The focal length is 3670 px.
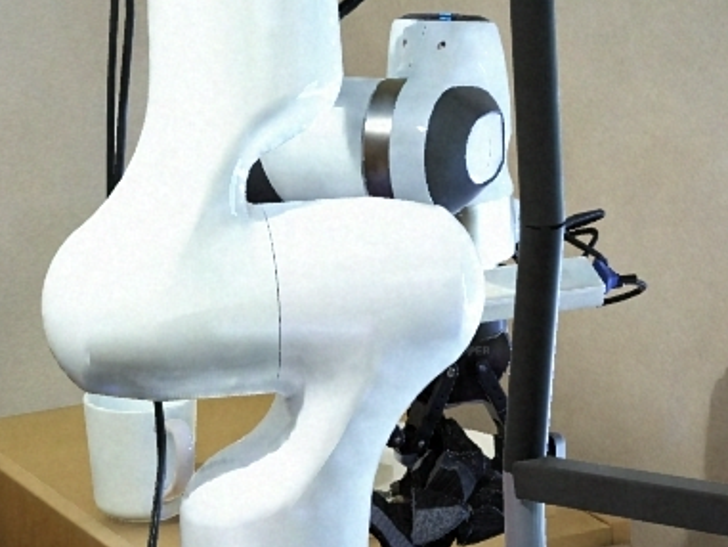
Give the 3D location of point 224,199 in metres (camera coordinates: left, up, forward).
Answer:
(0.079, 0.042, 2.073)

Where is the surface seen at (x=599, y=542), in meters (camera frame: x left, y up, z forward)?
(-0.191, -0.218, 2.974)

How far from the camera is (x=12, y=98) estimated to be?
3.452 m

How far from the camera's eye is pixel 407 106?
2480mm

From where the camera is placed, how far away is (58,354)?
209.4 centimetres

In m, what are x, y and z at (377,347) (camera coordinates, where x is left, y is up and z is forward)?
(-0.008, -0.042, 2.090)

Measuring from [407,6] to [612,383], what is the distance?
45.8cm

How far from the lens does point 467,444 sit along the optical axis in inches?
103.51

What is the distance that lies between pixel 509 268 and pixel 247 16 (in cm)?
53.8

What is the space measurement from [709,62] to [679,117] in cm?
7.1

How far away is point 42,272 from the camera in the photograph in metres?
3.505

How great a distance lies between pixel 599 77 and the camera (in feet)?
10.261

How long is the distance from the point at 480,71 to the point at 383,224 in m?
0.468

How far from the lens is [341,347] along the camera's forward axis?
2.087 meters

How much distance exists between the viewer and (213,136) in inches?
81.54

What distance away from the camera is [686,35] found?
299.2 centimetres
